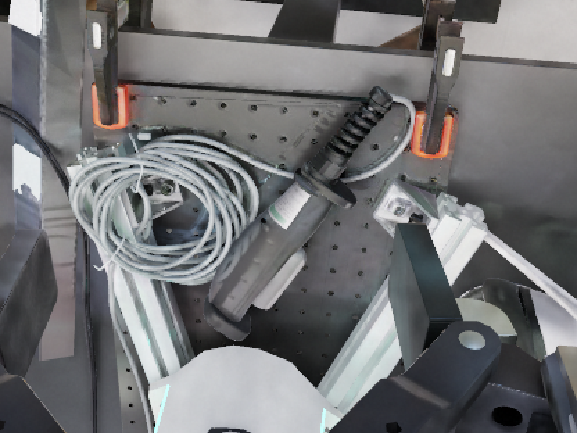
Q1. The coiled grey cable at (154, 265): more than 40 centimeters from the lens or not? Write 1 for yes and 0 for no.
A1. 1

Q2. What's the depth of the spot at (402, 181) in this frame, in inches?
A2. around 22.9 inches

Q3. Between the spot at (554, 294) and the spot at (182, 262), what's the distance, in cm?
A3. around 30.3 centimeters

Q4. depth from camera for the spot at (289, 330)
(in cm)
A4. around 67.6 centimeters

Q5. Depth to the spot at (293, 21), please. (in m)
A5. around 0.872 meters

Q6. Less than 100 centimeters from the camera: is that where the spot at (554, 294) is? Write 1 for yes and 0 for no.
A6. 1

